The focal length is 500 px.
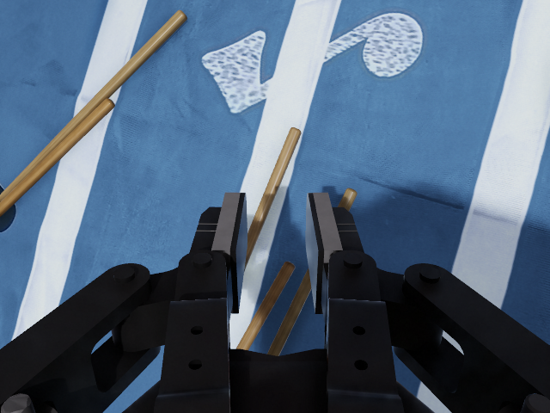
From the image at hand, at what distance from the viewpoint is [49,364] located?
0.10 meters

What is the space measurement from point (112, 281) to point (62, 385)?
2.6cm

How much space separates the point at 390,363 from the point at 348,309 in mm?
16

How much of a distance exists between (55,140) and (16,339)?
10.98 inches

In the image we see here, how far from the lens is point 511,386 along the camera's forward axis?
99 millimetres

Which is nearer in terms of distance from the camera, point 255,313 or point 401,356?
point 401,356

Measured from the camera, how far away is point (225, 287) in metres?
0.12

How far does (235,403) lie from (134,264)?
0.166ft

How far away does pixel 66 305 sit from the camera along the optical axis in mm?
114

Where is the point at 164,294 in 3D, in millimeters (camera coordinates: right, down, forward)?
(-27, 22, 125)

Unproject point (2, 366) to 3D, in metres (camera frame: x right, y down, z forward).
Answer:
(-0.053, 0.031, 0.098)

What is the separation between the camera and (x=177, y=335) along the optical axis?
0.322ft

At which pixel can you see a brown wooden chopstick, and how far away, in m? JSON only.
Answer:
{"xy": [283, 331], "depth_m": 0.303}

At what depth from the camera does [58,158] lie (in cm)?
35.5

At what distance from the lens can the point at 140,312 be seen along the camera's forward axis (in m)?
0.12

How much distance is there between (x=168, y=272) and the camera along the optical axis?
133 mm

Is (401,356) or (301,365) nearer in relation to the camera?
(301,365)

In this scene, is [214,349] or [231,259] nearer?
[214,349]
